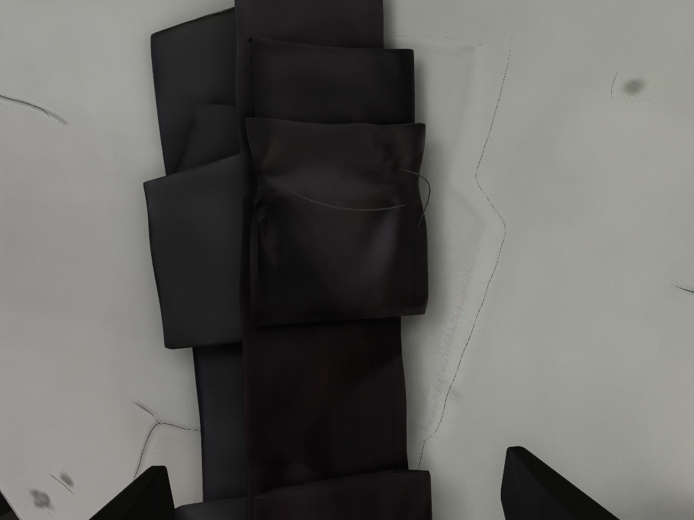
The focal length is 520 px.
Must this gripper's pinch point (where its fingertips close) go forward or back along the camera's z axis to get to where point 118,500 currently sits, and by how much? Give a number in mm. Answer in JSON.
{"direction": "back", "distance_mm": 17}

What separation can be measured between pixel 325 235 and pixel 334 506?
0.069 m

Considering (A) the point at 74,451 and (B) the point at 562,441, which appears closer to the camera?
(B) the point at 562,441

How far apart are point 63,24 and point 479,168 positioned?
16.0cm

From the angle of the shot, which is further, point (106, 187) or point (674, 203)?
point (106, 187)

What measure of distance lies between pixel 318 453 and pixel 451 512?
0.152 feet

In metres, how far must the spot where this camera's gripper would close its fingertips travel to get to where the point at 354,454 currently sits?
0.037

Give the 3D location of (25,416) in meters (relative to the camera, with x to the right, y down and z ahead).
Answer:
(-0.127, 0.062, 0.205)

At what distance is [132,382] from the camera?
188 millimetres

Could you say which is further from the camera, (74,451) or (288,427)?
(74,451)

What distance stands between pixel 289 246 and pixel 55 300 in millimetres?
117

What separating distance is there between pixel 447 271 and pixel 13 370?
175 millimetres

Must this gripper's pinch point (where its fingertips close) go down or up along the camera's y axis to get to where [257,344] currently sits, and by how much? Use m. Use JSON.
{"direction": "up", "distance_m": 0.023}

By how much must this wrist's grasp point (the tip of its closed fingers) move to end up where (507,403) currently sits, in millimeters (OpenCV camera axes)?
(47, -5, 40)

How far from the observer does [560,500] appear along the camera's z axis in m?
0.081

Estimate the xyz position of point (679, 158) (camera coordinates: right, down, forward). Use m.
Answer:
(0.083, -0.025, 0.130)

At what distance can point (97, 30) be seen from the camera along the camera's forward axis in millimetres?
186

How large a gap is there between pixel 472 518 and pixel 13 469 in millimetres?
180

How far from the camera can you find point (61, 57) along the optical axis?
0.630 feet

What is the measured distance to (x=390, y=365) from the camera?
0.478ft

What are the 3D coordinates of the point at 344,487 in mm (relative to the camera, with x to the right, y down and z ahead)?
(-1, 60, 137)

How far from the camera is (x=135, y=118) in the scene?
0.183 m

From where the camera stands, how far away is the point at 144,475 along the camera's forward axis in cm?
9.8

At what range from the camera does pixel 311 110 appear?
138 mm

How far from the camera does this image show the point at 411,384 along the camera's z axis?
0.155m
